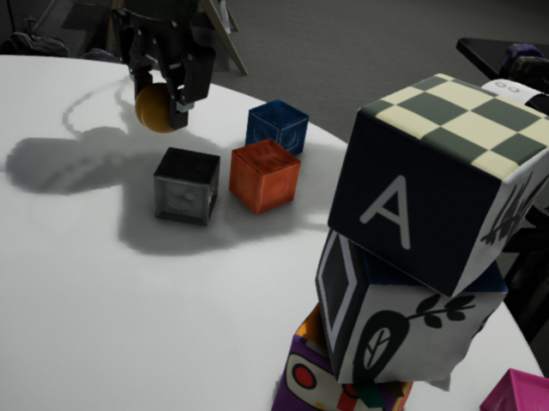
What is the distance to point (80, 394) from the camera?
1.131 feet

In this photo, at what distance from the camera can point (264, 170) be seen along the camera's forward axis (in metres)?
0.50

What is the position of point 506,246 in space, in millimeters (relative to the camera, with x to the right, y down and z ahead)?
(257, 45, 542)

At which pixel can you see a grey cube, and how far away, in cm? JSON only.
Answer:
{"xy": [180, 195], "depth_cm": 48.3}

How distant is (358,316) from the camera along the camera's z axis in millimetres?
255

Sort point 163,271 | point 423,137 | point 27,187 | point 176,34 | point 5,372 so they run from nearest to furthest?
point 423,137 → point 5,372 → point 163,271 → point 176,34 → point 27,187

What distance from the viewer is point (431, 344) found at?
0.890 feet

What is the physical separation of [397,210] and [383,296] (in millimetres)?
48

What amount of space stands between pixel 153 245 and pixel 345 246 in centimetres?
24.4

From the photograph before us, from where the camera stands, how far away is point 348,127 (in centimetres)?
230.7

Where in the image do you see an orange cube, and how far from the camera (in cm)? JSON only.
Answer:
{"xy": [270, 170], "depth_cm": 50.0}

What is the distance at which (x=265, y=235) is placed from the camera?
1.646ft

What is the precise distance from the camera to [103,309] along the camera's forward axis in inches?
15.89

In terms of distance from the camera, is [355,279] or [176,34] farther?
[176,34]

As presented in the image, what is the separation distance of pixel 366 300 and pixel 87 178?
1.280 ft

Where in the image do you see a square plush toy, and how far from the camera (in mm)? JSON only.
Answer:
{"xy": [386, 344], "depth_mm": 266}

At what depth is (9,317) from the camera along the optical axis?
386 mm

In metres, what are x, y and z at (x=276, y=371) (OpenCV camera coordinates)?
(0.002, 0.129, 0.380)

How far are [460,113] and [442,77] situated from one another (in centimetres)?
4.5

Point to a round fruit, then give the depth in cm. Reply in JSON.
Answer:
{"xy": [150, 115], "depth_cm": 53.9}

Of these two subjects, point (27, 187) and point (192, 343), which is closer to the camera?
point (192, 343)
